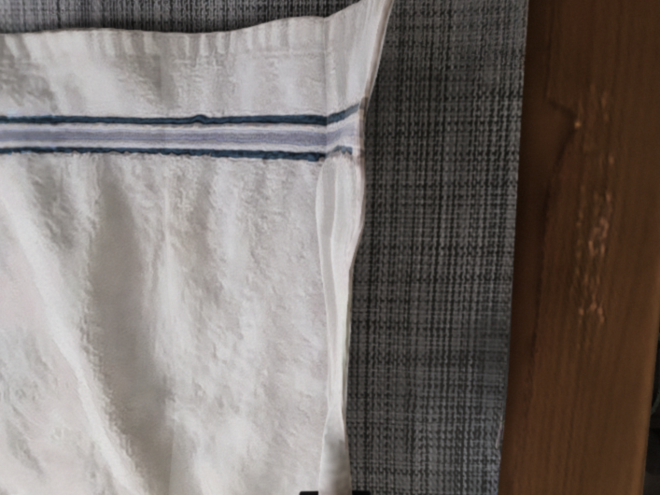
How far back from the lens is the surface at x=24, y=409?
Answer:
about 253 mm
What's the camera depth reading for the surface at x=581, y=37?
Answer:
about 231 mm
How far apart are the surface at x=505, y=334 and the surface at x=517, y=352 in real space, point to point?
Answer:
about 12 mm
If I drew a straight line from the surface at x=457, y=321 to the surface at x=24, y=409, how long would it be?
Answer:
about 208 mm
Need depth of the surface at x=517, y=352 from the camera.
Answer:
about 247 mm
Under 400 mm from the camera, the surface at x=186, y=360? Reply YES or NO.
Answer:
YES
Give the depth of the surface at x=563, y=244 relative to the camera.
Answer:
about 241 mm
